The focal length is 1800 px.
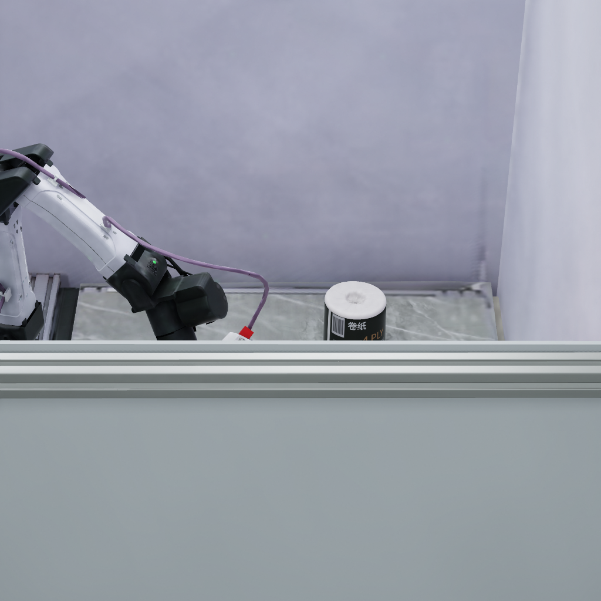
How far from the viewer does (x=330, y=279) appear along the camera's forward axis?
3121 mm

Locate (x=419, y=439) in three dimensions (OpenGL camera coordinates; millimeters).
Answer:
(112, -131, -1692)

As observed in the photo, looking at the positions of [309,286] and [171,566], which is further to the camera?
[309,286]

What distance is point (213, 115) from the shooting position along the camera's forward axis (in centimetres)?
289.8

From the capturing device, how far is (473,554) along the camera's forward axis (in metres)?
1.788

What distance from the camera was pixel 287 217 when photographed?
9.950ft

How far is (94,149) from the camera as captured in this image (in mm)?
2944

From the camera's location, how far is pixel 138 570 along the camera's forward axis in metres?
1.799

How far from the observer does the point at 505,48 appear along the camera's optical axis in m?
2.813

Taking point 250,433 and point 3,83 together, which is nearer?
point 250,433

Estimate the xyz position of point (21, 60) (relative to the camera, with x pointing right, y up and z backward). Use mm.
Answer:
(-440, 378, -2832)

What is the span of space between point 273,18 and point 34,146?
1.432 feet

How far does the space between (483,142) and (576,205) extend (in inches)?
26.05

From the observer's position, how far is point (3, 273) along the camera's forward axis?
2.705 meters

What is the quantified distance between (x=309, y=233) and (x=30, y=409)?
4.693 ft

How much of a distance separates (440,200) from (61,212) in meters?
0.707

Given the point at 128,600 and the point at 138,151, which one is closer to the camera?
the point at 128,600

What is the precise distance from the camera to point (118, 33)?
2.799 meters

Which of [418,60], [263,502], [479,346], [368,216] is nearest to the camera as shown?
[479,346]

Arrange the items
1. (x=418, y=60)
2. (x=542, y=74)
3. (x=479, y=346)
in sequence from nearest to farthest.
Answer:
(x=479, y=346) < (x=542, y=74) < (x=418, y=60)

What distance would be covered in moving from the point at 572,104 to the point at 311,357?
33.49 inches

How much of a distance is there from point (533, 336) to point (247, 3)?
674 mm

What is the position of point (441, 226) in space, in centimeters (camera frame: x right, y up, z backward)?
(23.9, 12.6, -303.6)
